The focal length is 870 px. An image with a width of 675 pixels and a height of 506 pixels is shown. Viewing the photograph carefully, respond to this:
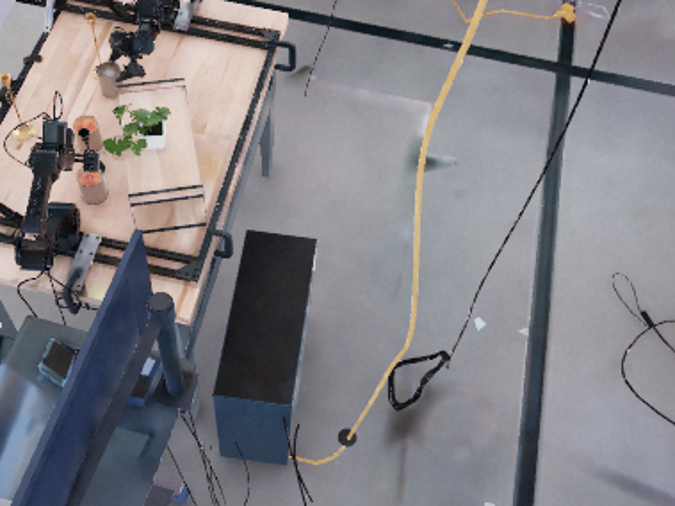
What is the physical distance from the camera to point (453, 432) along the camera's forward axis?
3142 mm

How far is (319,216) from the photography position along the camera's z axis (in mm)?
3599

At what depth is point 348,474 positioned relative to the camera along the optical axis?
9.936 ft

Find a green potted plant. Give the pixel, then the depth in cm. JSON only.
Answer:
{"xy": [154, 130], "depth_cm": 244.4}

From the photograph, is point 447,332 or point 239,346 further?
point 447,332

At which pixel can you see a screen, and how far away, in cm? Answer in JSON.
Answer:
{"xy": [81, 471], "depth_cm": 168.5}

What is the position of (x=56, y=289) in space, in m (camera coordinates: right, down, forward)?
(-0.772, 0.100, 2.388)

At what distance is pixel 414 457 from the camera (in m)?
3.081

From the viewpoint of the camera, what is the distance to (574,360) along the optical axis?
3.332m

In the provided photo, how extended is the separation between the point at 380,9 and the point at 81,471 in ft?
10.257

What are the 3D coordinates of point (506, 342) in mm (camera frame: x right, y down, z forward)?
(648, 344, 3351)

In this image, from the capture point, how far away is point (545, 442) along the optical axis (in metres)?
3.147

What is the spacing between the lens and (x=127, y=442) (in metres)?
2.034

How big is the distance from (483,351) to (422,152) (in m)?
1.761

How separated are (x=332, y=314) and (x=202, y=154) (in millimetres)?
959

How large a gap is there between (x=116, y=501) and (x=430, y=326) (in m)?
1.667

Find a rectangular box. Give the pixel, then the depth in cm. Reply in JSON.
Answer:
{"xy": [276, 310], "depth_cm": 271.5}

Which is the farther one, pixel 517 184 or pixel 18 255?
pixel 517 184

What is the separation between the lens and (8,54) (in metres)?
3.943
